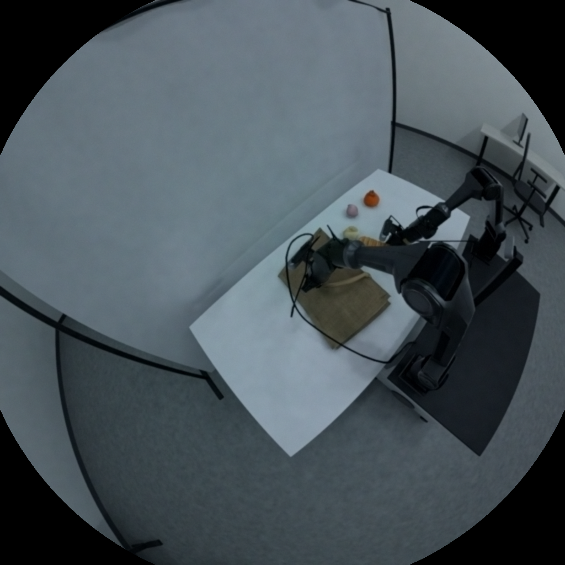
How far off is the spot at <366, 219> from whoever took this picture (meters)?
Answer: That's 0.930m.
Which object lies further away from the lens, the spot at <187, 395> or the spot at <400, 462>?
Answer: The spot at <187, 395> is further.
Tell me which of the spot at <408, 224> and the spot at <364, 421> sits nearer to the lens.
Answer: It's the spot at <408, 224>.
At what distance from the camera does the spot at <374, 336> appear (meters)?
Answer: Maybe 0.671m.
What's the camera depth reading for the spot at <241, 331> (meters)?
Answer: Roughly 0.793m from the viewpoint.
